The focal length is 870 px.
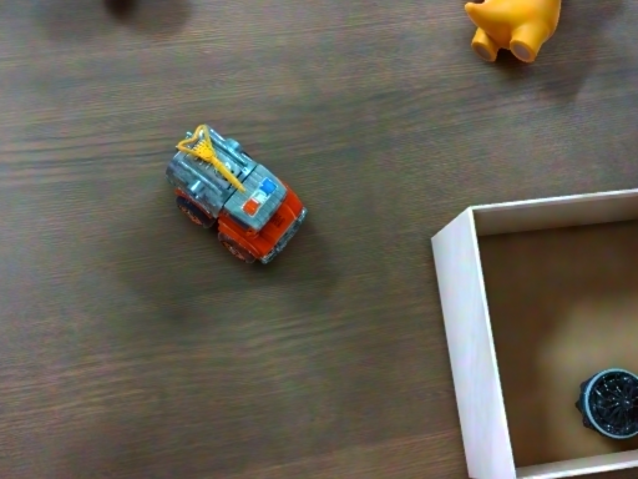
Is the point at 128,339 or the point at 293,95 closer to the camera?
the point at 128,339

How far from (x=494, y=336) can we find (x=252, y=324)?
0.19 meters

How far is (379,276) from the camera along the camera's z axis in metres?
0.68

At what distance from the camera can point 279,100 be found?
700 mm

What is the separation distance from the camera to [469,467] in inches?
25.69

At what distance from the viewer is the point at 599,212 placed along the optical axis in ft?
2.19

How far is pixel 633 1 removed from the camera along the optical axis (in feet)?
2.50

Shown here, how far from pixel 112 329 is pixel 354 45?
0.30 meters

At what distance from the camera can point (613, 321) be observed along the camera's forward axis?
695 mm

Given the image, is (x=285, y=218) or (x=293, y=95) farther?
(x=293, y=95)

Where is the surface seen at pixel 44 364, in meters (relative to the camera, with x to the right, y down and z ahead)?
(-0.199, 0.091, 0.633)

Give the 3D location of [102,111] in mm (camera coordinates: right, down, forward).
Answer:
(-168, -99, 679)

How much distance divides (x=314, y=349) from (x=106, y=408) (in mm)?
158

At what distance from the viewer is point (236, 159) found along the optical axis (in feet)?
2.01

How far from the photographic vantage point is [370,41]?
0.72m

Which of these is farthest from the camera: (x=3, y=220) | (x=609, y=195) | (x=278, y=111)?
(x=278, y=111)

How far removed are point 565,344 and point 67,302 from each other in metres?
0.38

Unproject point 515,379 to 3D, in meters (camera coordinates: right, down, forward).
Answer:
(0.151, 0.108, 0.674)

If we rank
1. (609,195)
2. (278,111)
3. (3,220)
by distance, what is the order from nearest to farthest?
(609,195) → (3,220) → (278,111)

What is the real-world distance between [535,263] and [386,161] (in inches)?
5.65

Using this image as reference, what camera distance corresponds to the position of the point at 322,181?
2.265 feet

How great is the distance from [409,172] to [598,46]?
20.6cm
